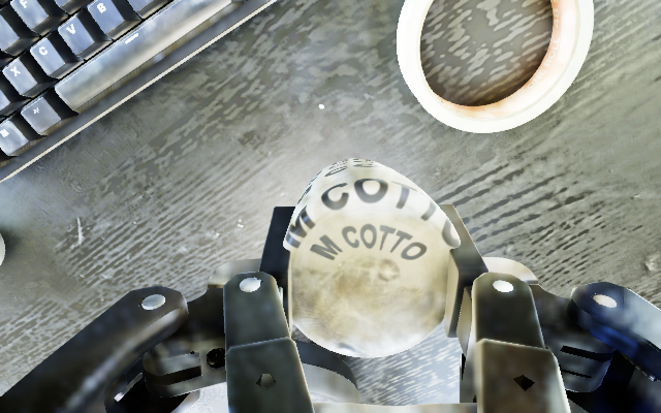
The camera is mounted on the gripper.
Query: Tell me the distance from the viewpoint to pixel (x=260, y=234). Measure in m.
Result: The depth is 0.298 metres.
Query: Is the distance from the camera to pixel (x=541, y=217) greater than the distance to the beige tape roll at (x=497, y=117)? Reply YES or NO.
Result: YES
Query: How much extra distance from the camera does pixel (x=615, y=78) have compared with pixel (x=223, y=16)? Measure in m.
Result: Pixel (x=615, y=78) is 0.037 metres farther back.
